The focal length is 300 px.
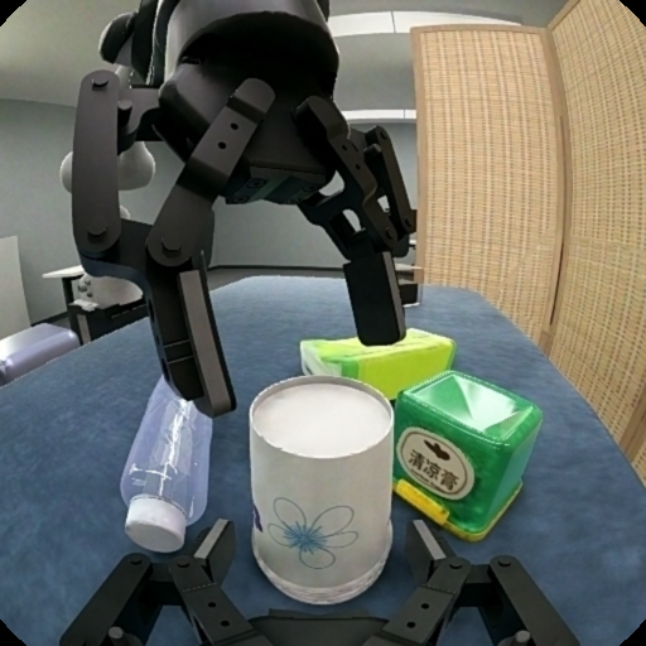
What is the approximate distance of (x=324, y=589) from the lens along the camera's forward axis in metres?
0.10

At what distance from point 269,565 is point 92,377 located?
1.123 feet

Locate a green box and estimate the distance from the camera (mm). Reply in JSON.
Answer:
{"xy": [439, 429], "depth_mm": 148}

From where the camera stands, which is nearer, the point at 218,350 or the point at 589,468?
the point at 218,350

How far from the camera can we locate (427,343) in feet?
0.99

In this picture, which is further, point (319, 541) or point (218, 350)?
point (319, 541)

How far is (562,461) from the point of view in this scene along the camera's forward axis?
178 millimetres

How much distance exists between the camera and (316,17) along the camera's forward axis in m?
0.07

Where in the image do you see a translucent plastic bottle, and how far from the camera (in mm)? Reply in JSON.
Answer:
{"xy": [172, 420], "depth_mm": 169}

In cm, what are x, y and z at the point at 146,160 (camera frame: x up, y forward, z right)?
(39.6, 57.7, -43.0)

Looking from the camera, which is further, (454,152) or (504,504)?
(454,152)

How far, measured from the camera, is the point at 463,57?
0.66 metres

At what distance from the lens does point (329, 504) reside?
8.7 cm

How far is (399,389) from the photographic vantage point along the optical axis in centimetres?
28.3

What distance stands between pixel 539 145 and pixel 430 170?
38.5 cm

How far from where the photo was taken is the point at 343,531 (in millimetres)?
91

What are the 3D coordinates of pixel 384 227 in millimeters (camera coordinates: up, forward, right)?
(39, 117, 25)

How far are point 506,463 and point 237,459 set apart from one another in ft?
0.60

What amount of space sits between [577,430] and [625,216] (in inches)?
24.10
